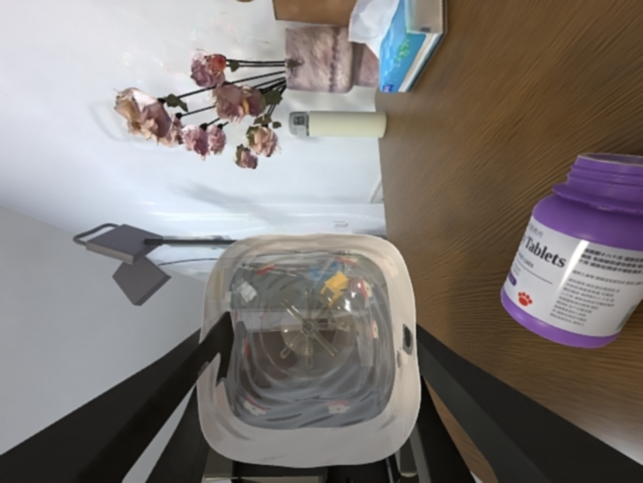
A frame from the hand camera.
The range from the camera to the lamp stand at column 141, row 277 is 107.0 cm.
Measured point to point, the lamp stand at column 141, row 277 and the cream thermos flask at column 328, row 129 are 94.1 cm apart.
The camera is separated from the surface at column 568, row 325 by 14.5 cm.
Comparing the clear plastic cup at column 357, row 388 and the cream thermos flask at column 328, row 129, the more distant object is the cream thermos flask.
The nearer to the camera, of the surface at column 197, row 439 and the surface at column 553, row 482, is the surface at column 553, row 482.
